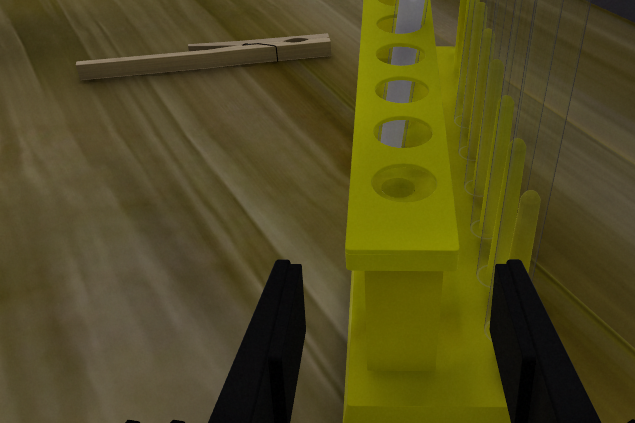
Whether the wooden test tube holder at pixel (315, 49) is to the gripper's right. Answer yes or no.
No
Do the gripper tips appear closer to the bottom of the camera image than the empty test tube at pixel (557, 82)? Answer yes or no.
Yes.
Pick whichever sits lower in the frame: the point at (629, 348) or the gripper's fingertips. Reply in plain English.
In the frame, the point at (629, 348) appears lower than the gripper's fingertips.
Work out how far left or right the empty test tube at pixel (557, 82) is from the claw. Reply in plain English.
The sideways correction needed to align the end effector with the empty test tube at pixel (557, 82) is 0.045 metres to the right.
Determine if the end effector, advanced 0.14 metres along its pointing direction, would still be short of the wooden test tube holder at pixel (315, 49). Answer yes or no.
Yes
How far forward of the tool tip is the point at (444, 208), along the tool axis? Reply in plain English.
The forward distance from the fingertips along the approach axis to the point at (444, 208) is 0.035 metres.
